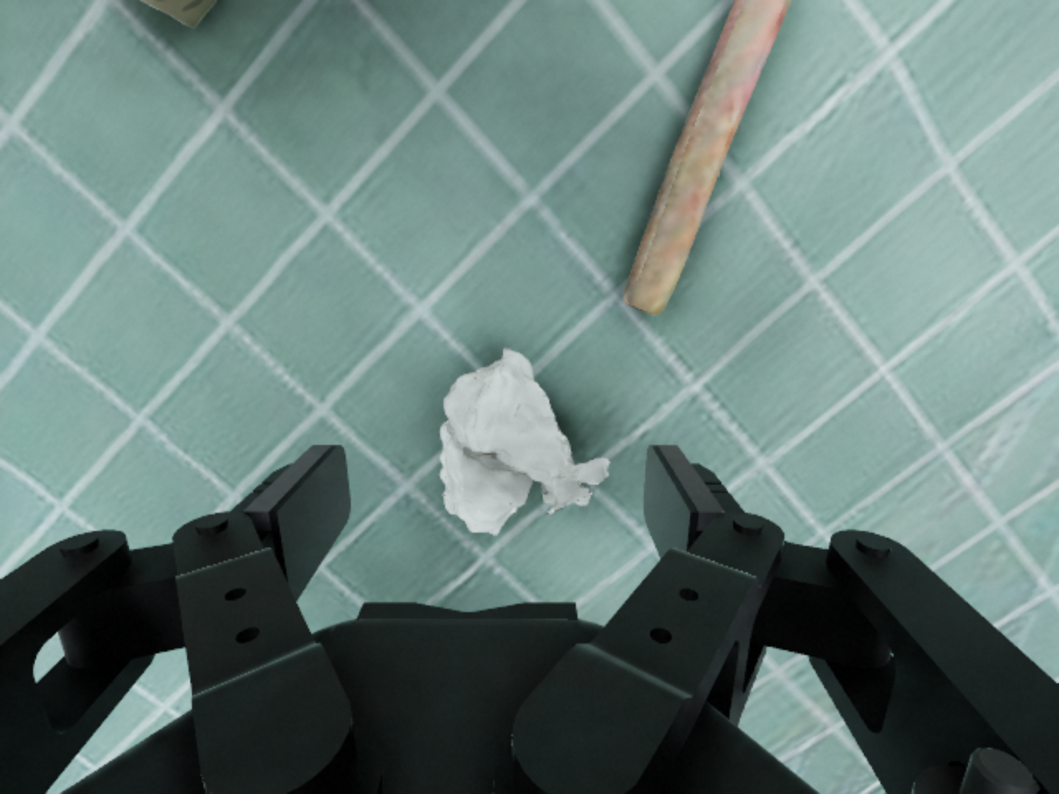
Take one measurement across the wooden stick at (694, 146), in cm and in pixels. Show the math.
Real size ≈ 1.3 cm
Opposite edges: (678, 140), (724, 159)
Size in the image = √((724 − 678)² + (159 − 140)²) = 50 px
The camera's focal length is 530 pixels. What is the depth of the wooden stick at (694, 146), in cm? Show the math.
Distance from the camera = focal length × real size / size in the image = 530 × 1.3 / 50 = 13.8 cm
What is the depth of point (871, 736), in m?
0.076
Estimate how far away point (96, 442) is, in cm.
17.8
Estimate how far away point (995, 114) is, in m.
0.149
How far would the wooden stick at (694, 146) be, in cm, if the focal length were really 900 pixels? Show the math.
Distance from the camera = focal length × real size / size in the image = 900 × 1.3 / 50 = 23.4 cm
